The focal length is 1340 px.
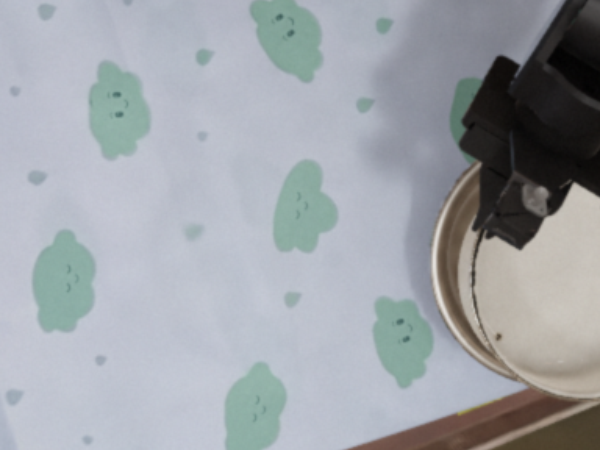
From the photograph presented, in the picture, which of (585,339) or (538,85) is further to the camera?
(585,339)

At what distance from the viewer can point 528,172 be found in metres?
0.74

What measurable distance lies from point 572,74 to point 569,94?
1.4cm

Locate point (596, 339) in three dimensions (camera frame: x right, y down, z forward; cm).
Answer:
(20.9, 8.1, 93.5)

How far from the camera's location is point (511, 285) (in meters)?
0.93

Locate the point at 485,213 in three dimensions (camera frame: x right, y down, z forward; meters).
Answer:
(0.115, -0.007, 0.828)

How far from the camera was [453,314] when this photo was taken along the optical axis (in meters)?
0.93

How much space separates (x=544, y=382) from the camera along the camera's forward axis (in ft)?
2.90

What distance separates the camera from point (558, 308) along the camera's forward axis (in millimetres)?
930

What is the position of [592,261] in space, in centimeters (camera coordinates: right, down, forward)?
(20.6, 2.6, 93.3)

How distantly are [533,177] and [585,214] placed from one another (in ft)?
0.66

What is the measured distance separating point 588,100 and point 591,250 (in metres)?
0.23

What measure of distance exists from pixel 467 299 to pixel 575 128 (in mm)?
177

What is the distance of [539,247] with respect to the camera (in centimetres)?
92.7

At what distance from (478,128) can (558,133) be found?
0.05 metres

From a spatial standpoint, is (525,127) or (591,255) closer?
(525,127)

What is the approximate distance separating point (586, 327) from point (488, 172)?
0.660 feet

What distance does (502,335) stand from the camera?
3.034 feet

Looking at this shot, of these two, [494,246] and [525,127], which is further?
[494,246]

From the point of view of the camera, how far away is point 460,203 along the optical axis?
3.092 ft

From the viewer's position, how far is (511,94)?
754 millimetres
